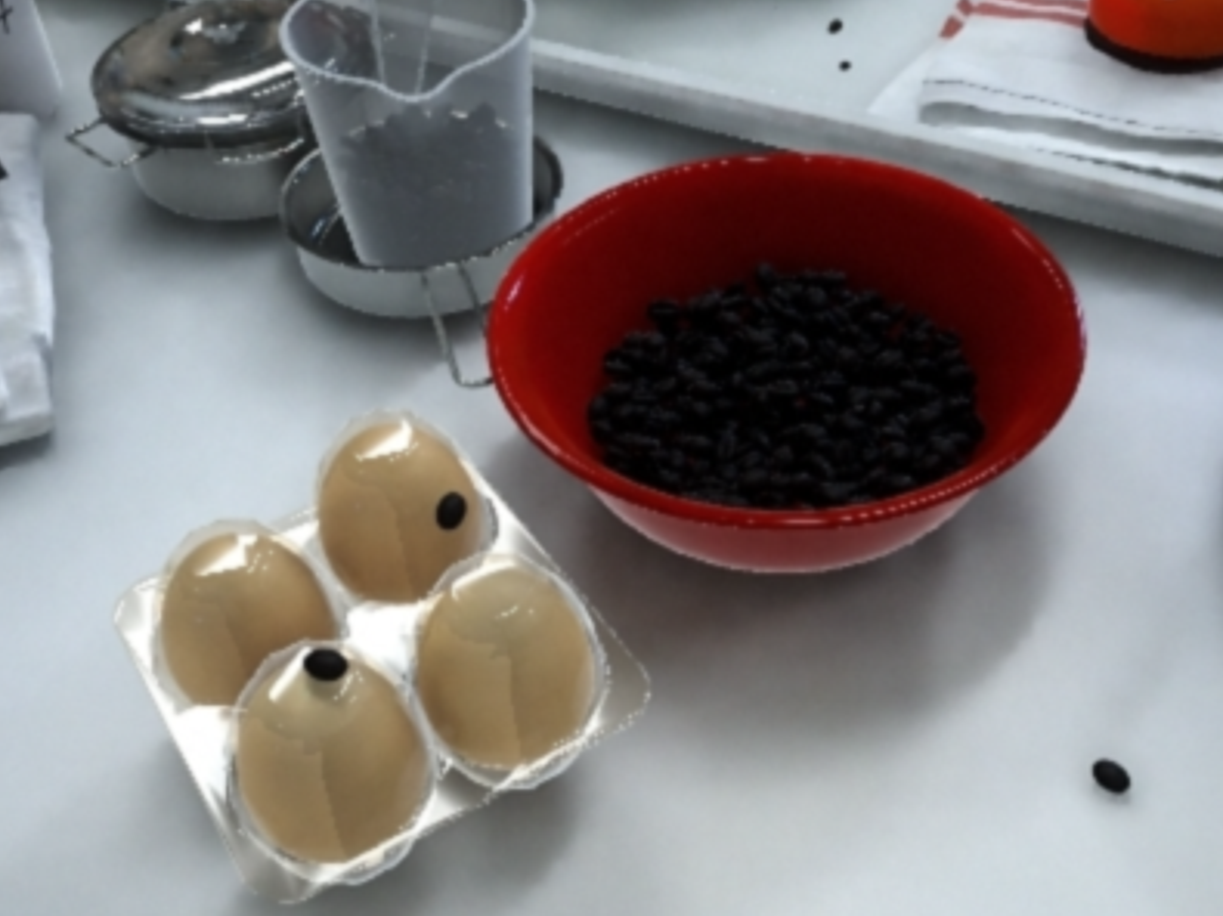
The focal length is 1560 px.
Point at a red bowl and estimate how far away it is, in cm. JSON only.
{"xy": [797, 224], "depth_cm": 49.4}
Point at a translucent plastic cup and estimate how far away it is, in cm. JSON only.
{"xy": [413, 125], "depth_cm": 48.0}
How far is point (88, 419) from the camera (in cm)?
49.5
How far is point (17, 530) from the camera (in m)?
0.460
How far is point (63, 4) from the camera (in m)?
0.704
